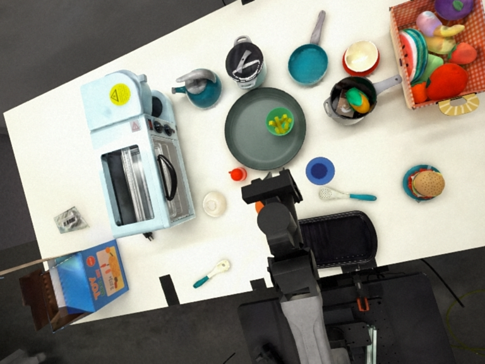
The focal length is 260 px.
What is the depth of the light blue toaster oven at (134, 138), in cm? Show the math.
Physical size ≈ 44.5 cm
Edge pixels: (119, 70), (155, 230)
Size in pixels = √((155 - 119)² + (230 - 70)²) = 164 px
Depth = focal length × physical size / size in pixels = 260 × 44.5 / 164 = 70.5 cm
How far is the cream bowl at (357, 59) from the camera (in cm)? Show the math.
Physical size ≈ 8.3 cm
Edge pixels: (350, 45), (371, 66)
Size in pixels = √((371 - 350)² + (66 - 45)²) = 30 px
Depth = focal length × physical size / size in pixels = 260 × 8.3 / 30 = 71.9 cm
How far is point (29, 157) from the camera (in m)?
1.066
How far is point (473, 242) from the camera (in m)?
0.705
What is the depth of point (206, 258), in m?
0.897
